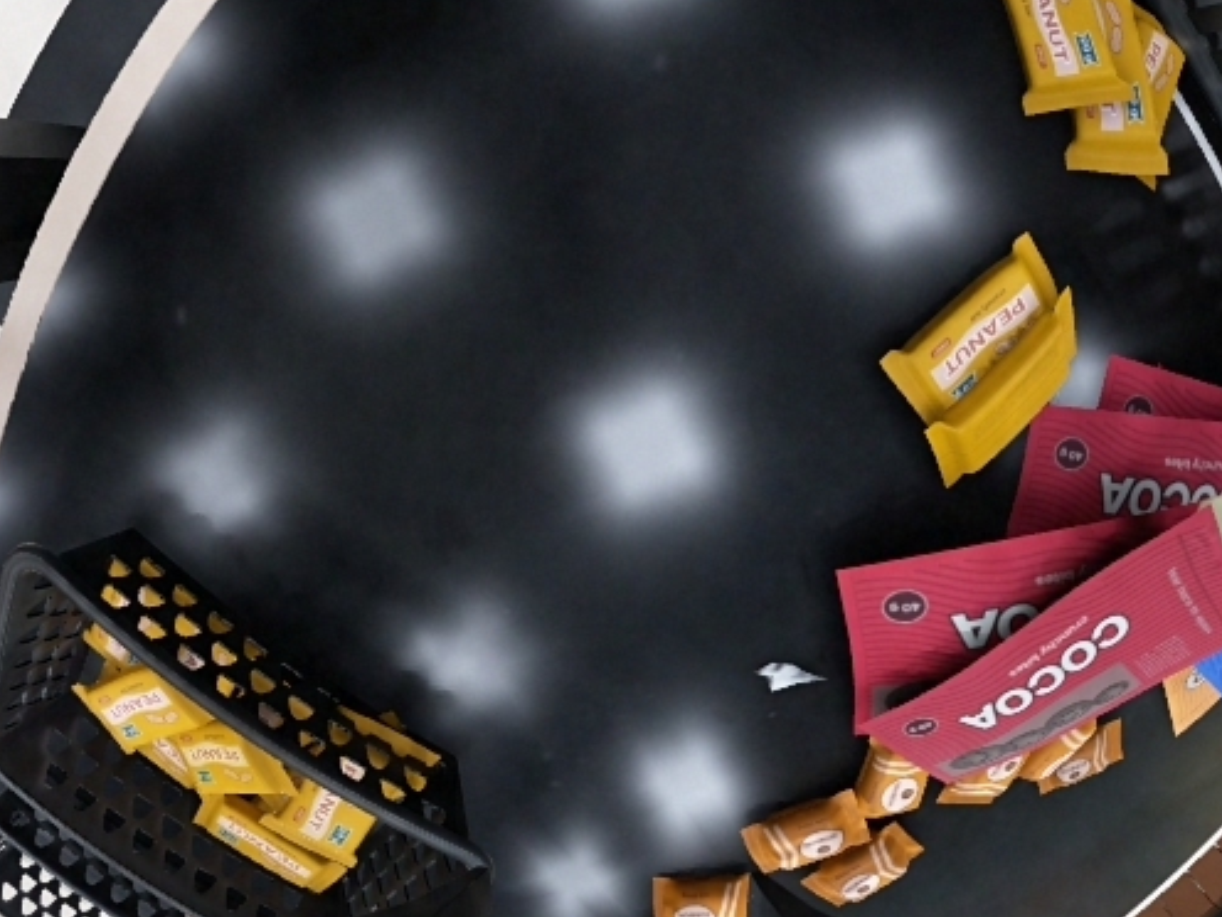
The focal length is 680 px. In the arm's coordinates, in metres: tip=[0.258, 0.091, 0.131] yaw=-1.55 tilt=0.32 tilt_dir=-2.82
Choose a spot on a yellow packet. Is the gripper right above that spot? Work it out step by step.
Yellow packet: at (1053, 38)
Spot straight below the gripper: (598, 630)
Offset right in the image ≈ 0.159 m
Offset up in the image ≈ 0.217 m
Image right, in the arm's axes = (cos(yaw), sin(yaw)) = (cos(-1.55), sin(-1.55)) = (0.021, -1.000)
Image up, in the arm's axes = (-sin(yaw), cos(yaw)) = (1.000, 0.021)
Move = offset right × image right + offset up × image up = 0.159 × (0.021, -1.000) + 0.217 × (1.000, 0.021) = (0.220, -0.154) m
New position = tip + move = (0.258, 0.091) + (0.220, -0.154) = (0.478, -0.063) m
Distance to move = √(0.220² + (-0.154)²) = 0.269 m
Lined up (within 0.02 m)? 0.269 ≥ 0.02, so no
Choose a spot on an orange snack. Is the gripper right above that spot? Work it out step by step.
Orange snack: at (671, 896)
Spot straight below the gripper: (598, 630)
Offset right in the image ≈ 0.028 m
Offset up in the image ≈ -0.160 m
Image right, in the arm's axes = (cos(yaw), sin(yaw)) = (cos(-1.55), sin(-1.55)) = (0.021, -1.000)
Image up, in the arm's axes = (-sin(yaw), cos(yaw)) = (1.000, 0.021)
Move = offset right × image right + offset up × image up = 0.028 × (0.021, -1.000) + (-0.160) × (1.000, 0.021) = (-0.159, -0.031) m
New position = tip + move = (0.258, 0.091) + (-0.159, -0.031) = (0.099, 0.060) m
Distance to move = √((-0.159)² + (-0.031)²) = 0.162 m
Lined up (within 0.02 m)? 0.162 ≥ 0.02, so no
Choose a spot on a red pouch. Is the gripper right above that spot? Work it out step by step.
Red pouch: at (1137, 619)
Spot straight below the gripper: (598, 630)
Offset right in the image ≈ 0.193 m
Offset up in the image ≈ 0.015 m
Image right, in the arm's axes = (cos(yaw), sin(yaw)) = (cos(-1.55), sin(-1.55)) = (0.021, -1.000)
Image up, in the arm's axes = (-sin(yaw), cos(yaw)) = (1.000, 0.021)
Move = offset right × image right + offset up × image up = 0.193 × (0.021, -1.000) + 0.015 × (1.000, 0.021) = (0.019, -0.193) m
New position = tip + move = (0.258, 0.091) + (0.019, -0.193) = (0.277, -0.102) m
Distance to move = √(0.019² + (-0.193)²) = 0.194 m
Lined up (within 0.02 m)? 0.194 ≥ 0.02, so no
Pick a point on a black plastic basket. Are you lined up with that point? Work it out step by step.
Black plastic basket: at (18, 767)
Spot straight below the gripper: (598, 630)
Offset right in the image ≈ -0.264 m
Offset up in the image ≈ -0.053 m
Image right, in the arm's axes = (cos(yaw), sin(yaw)) = (cos(-1.55), sin(-1.55)) = (0.021, -1.000)
Image up, in the arm's axes = (-sin(yaw), cos(yaw)) = (1.000, 0.021)
Move = offset right × image right + offset up × image up = -0.264 × (0.021, -1.000) + (-0.053) × (1.000, 0.021) = (-0.059, 0.263) m
New position = tip + move = (0.258, 0.091) + (-0.059, 0.263) = (0.199, 0.354) m
Distance to move = √((-0.059)² + 0.263²) = 0.270 m
Lined up (within 0.02 m)? 0.270 ≥ 0.02, so no
